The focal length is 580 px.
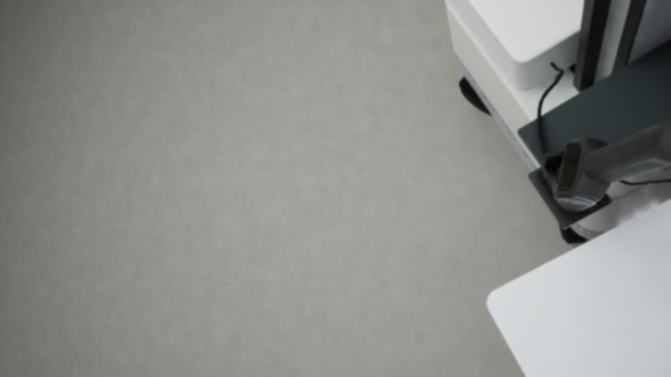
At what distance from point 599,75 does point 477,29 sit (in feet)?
0.97

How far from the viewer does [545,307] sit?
3.448ft

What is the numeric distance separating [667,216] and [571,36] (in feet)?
1.37

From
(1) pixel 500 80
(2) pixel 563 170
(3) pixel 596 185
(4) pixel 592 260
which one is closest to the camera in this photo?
(3) pixel 596 185

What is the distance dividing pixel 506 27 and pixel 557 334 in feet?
2.11

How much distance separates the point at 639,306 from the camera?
1005mm

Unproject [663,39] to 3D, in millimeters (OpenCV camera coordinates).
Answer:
(604, -276, 1071)

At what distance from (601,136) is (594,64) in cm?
22.7

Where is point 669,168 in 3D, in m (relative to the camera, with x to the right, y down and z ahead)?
(0.699, -0.043, 1.215)

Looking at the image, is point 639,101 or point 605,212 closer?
point 639,101

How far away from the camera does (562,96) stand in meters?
1.33

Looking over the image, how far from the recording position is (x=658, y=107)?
1053mm

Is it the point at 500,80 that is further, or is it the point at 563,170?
the point at 500,80

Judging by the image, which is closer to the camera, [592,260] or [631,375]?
[631,375]

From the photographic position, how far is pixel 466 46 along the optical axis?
60.31 inches

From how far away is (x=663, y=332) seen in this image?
98.3cm

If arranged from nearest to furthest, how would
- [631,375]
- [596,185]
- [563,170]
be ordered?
1. [596,185]
2. [563,170]
3. [631,375]

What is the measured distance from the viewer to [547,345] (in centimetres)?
103.3

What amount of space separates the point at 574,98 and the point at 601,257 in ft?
0.99

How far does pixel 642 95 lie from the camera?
1.07 m

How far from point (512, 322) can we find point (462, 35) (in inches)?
30.42

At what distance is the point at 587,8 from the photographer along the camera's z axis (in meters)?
1.02

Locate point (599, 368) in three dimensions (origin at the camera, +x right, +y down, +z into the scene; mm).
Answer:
(453, 309, 998)
